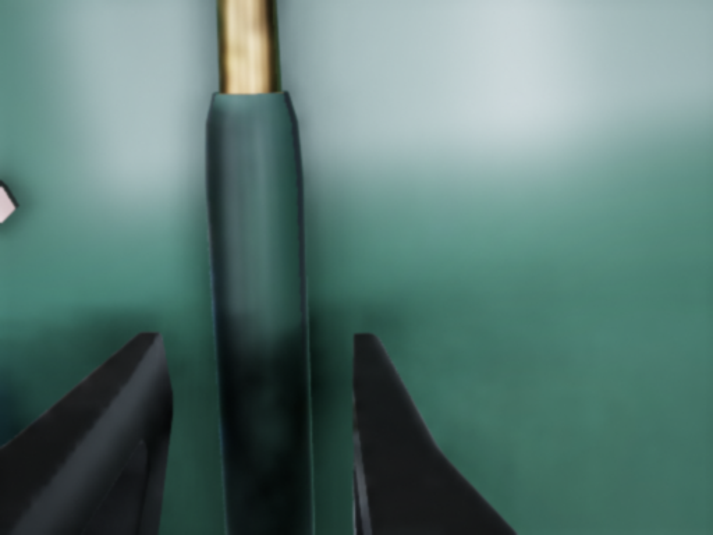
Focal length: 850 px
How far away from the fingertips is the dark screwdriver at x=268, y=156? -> 2.9 centimeters
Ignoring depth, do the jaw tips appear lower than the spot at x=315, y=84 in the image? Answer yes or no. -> yes
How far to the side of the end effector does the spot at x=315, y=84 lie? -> 0.7 centimeters to the right
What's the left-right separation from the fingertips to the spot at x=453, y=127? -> 2.8 centimeters to the right
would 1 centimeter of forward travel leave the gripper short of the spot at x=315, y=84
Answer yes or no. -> yes
